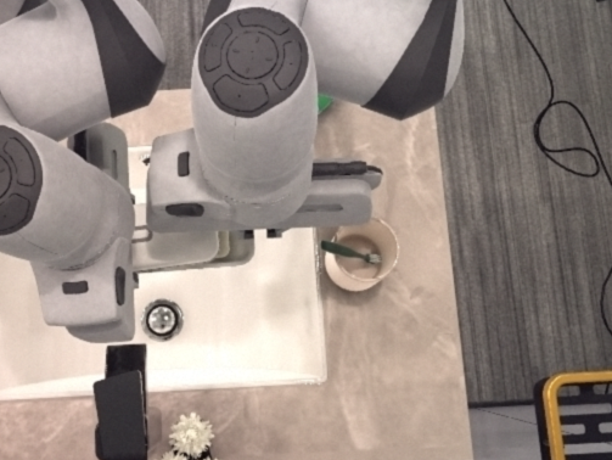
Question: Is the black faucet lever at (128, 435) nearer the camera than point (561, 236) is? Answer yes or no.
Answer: Yes

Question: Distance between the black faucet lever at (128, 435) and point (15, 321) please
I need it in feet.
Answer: 1.1 ft

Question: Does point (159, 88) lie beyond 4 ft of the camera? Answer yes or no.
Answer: Yes

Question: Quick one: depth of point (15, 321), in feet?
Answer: 3.2 ft

